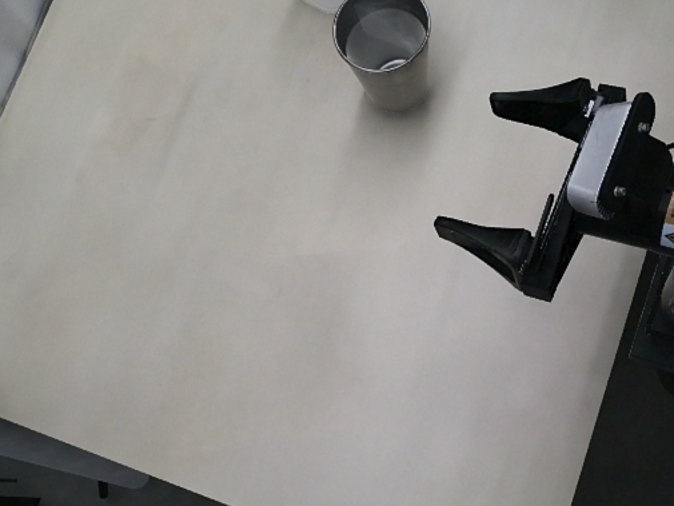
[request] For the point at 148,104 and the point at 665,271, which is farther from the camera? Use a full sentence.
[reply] Of the point at 148,104 and the point at 665,271, the one with the larger depth is the point at 148,104.
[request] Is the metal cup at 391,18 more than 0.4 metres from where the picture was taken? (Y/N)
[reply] Y
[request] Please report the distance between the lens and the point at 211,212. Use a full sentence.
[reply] The camera sees the point at 211,212 at a depth of 0.992 metres.
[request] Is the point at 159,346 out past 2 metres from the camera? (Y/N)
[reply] N
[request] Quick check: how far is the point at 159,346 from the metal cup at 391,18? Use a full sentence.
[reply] The point at 159,346 and the metal cup at 391,18 sit about 0.385 metres from each other.
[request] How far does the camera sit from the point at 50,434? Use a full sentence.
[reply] The estimated depth of the point at 50,434 from the camera is 0.962 metres.
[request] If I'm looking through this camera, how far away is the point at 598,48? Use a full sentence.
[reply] Along the camera's viewing axis, the point at 598,48 is 0.963 metres out.
